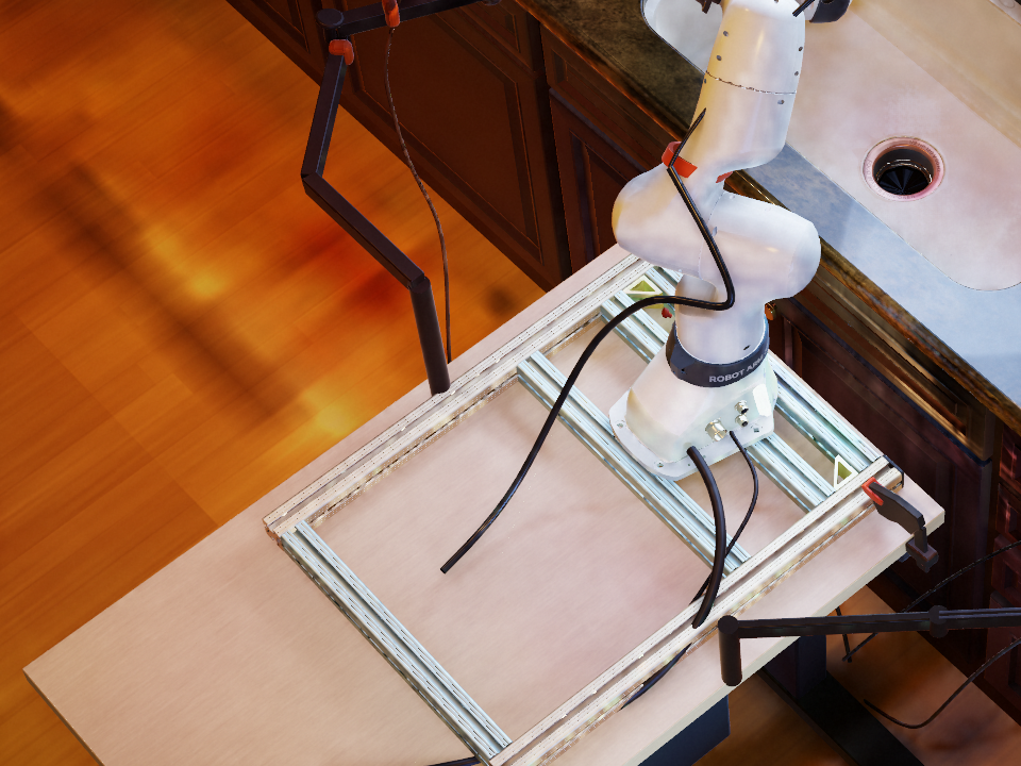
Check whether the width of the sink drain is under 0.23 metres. Yes
